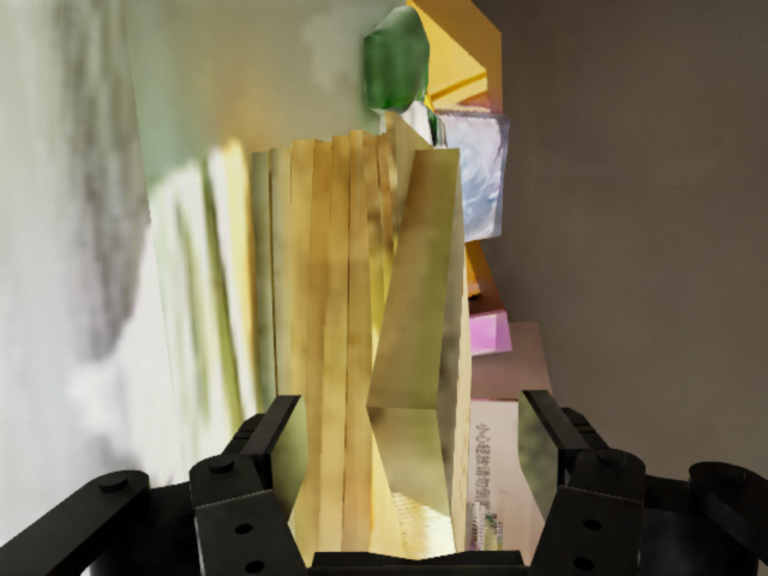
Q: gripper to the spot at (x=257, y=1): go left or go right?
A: Left.
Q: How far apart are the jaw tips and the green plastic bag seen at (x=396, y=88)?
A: 302 millimeters.
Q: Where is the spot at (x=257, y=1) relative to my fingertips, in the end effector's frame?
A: Left by 59 millimeters; up by 134 millimeters; forward by 85 millimeters.
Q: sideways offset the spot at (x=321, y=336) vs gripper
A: Left by 33 millimeters.
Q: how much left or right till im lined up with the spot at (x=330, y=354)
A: Left by 28 millimeters.
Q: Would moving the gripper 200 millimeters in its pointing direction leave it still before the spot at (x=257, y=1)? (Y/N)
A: N.
